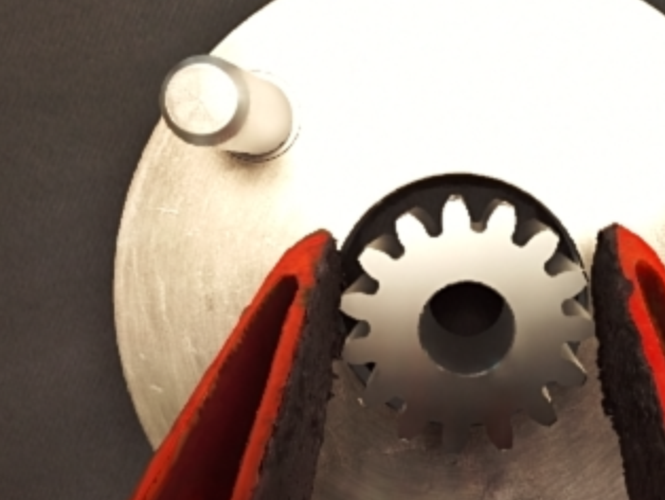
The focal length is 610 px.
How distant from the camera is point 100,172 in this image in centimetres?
14.2

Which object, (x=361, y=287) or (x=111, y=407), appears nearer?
(x=361, y=287)

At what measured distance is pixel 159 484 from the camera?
76 millimetres

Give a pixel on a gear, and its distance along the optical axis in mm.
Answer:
[401,359], 101 mm

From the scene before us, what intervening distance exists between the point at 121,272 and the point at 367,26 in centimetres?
6.9

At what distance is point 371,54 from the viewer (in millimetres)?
118

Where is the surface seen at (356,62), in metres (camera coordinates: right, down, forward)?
(0.005, -0.037, 0.119)

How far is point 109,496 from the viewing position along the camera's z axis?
0.491 ft

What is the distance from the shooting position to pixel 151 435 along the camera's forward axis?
0.449ft

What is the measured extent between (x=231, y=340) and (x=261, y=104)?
0.039 metres

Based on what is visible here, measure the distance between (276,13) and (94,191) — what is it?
54 mm

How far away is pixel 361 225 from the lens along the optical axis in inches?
5.16

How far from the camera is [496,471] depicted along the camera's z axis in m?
0.123

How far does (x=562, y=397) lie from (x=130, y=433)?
0.302ft

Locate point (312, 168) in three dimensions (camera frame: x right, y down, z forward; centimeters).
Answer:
(-0.3, -1.6, 12.4)

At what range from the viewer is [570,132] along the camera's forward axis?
0.112 m
